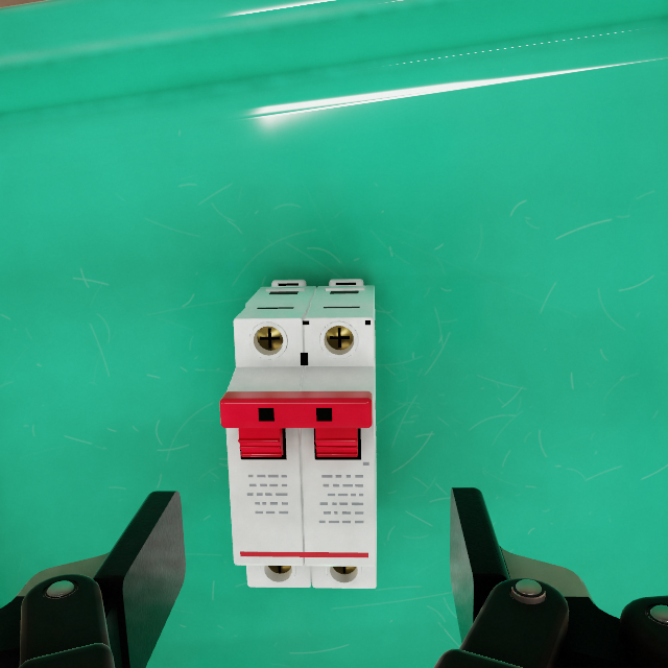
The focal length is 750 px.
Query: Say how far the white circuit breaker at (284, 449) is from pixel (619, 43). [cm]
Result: 15.0 centimeters.
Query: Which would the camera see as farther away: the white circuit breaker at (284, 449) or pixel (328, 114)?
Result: Pixel (328, 114).
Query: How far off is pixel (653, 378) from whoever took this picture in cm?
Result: 23.6 centimeters.
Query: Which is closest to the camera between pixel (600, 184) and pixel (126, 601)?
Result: Pixel (126, 601).
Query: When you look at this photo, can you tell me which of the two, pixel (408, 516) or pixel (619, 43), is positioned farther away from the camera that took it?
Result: Pixel (408, 516).
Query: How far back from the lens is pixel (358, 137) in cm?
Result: 22.4 centimeters.
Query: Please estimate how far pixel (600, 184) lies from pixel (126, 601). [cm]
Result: 17.6 centimeters.
